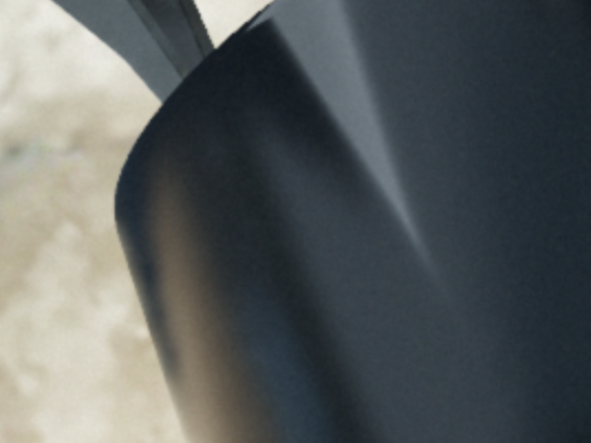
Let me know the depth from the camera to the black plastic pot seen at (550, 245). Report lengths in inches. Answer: 9.5in
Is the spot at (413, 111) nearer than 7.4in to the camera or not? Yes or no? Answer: No
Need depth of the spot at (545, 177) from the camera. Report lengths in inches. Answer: 9.6in
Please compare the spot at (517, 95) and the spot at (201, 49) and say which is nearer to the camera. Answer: The spot at (517, 95)
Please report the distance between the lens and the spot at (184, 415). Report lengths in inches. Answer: 11.3in
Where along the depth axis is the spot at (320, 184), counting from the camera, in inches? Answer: 10.1in
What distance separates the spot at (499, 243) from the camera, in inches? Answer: 9.6in
